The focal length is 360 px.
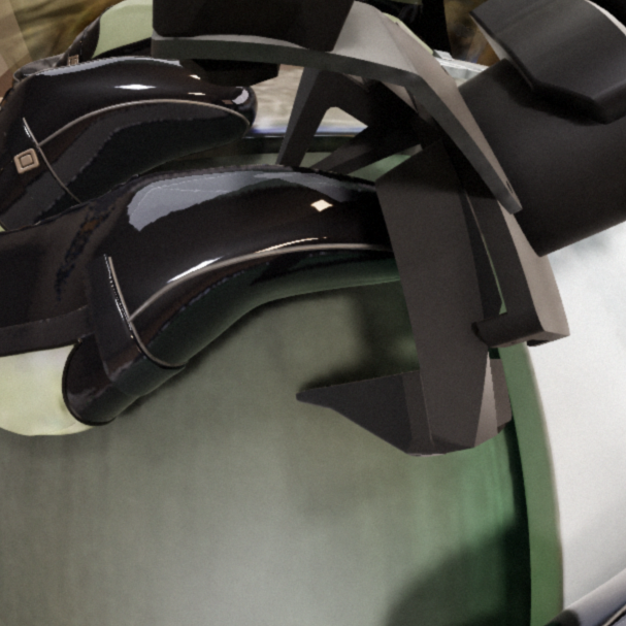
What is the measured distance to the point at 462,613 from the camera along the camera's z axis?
114 mm

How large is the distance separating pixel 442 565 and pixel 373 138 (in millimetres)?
197

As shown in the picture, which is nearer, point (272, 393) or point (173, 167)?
point (272, 393)

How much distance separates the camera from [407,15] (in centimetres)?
48.3

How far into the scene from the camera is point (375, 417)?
0.292 ft

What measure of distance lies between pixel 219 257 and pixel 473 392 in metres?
0.081

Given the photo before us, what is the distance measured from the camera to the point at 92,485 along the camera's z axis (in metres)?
0.133

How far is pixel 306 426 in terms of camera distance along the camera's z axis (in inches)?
6.12

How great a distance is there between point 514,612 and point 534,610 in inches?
0.68

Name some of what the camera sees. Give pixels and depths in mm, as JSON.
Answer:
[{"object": "shoe", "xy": [4, 315], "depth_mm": 109}]

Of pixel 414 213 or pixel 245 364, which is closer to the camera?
pixel 414 213

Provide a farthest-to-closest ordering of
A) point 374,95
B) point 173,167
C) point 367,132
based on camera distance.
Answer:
point 173,167 > point 367,132 > point 374,95

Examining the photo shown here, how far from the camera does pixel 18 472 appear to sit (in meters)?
0.129

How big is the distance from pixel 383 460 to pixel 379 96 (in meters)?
0.152

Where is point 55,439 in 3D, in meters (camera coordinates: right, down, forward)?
(-0.128, 0.064, 0.140)

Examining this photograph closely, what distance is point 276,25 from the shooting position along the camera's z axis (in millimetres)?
36

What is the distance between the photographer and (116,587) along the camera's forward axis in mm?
111

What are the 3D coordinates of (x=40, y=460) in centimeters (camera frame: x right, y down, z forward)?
(-13.6, 7.5, 13.4)
